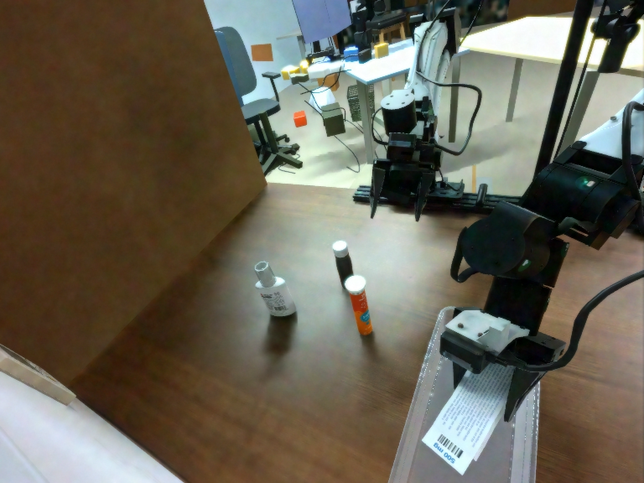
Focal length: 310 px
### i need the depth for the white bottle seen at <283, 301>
Close to 63.1 centimetres.

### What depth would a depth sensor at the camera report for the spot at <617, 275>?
It's 57.0 centimetres away.

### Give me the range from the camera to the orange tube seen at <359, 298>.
Roughly 51.7 centimetres from the viewpoint.

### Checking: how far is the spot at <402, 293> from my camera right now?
It's roughly 64.3 centimetres from the lens.

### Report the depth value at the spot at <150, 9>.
66.8 centimetres, roughly.

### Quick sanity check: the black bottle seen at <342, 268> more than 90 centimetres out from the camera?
nope

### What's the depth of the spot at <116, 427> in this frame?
56.0 centimetres, roughly.

